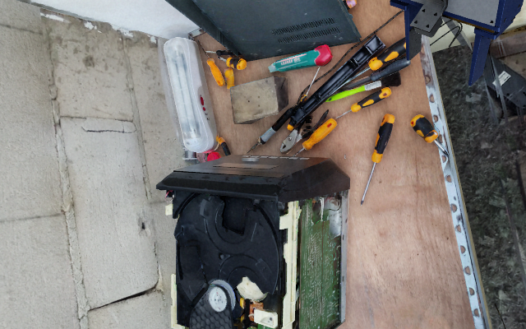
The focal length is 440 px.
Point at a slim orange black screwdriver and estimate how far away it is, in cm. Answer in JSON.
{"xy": [375, 99], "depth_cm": 90.5}
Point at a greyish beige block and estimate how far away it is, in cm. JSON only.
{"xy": [259, 102], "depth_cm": 99.8}
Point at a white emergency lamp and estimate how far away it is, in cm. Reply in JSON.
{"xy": [198, 104], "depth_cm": 111.0}
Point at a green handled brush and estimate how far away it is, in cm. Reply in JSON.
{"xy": [389, 79], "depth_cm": 90.1}
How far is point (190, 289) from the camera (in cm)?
85.8
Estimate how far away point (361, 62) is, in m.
0.931
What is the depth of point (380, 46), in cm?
91.1
